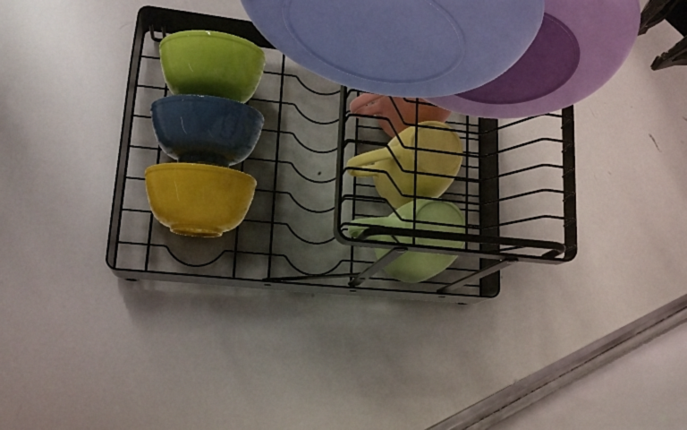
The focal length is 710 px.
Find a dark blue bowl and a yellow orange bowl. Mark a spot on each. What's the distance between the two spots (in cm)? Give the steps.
Dark blue bowl: pixel (215, 142), depth ≈ 69.7 cm
Yellow orange bowl: pixel (202, 211), depth ≈ 67.9 cm
Gap in the image plane ≈ 6.8 cm
Depth gap = 69.7 - 67.9 = 1.8 cm
Distance = √(gap in the image plane² + depth gap²) = √(6.8² + 1.8²) = 7.0 cm
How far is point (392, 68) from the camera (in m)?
0.476
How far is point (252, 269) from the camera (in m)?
0.783
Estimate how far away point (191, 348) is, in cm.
75.1
